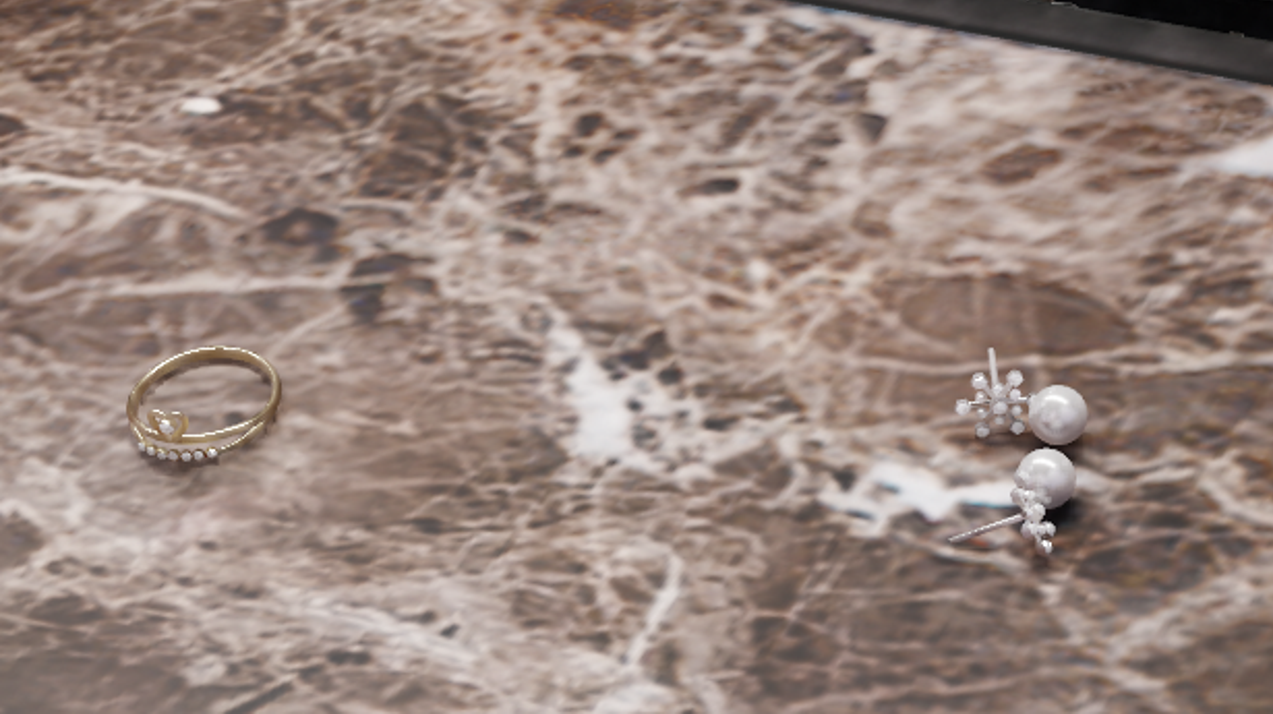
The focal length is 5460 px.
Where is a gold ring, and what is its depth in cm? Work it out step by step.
Location: (208, 352)
Endpoints: (130, 426), (279, 377)
Span in pixels = √((279 - 130)² + (426 - 377)²) = 157 px
Physical span ≈ 2.0 cm
Distance from the camera = focal length × physical span / span in pixels = 5460 × 2.0 / 157 = 69.6 cm
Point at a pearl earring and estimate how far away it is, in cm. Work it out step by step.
Location: (1058, 417)
Endpoints: (971, 384), (1076, 438)
Span in pixels = √((1076 - 971)² + (438 - 384)²) = 118 px
Physical span ≈ 1.4 cm
Distance from the camera = focal length × physical span / span in pixels = 5460 × 1.4 / 118 = 64.8 cm
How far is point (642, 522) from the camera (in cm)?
65.6
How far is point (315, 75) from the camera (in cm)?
73.5
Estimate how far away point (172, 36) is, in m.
0.747
